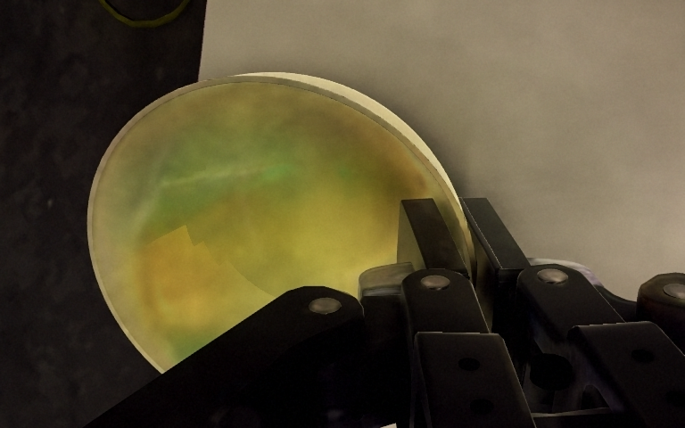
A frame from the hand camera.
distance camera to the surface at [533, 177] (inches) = 7
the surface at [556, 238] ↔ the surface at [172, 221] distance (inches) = 3
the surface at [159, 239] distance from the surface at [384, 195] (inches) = 2
